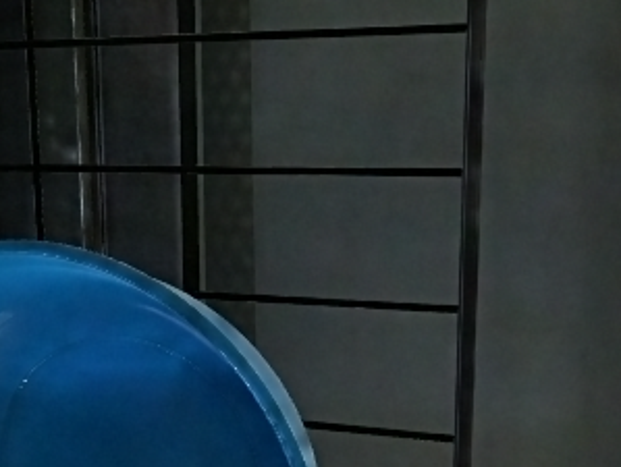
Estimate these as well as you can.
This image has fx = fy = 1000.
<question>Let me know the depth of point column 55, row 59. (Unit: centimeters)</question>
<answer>roughly 30.7 cm</answer>
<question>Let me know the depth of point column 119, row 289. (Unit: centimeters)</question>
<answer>roughly 21.0 cm</answer>
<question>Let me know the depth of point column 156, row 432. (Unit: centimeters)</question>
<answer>roughly 21.8 cm</answer>
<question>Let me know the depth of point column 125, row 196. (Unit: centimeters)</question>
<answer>roughly 30.3 cm</answer>
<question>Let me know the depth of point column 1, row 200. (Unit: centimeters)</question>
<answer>roughly 32.1 cm</answer>
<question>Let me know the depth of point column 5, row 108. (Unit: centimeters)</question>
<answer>roughly 31.8 cm</answer>
